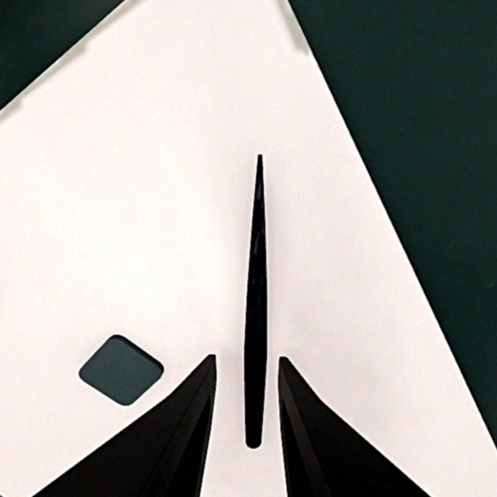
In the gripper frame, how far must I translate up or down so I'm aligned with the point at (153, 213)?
Target offset 6.2 cm up.
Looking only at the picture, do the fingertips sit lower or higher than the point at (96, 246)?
The fingertips are lower in the picture.
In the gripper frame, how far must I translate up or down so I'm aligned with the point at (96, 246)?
Target offset 4.9 cm up.
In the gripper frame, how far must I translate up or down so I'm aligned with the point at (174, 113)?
Target offset 9.6 cm up.
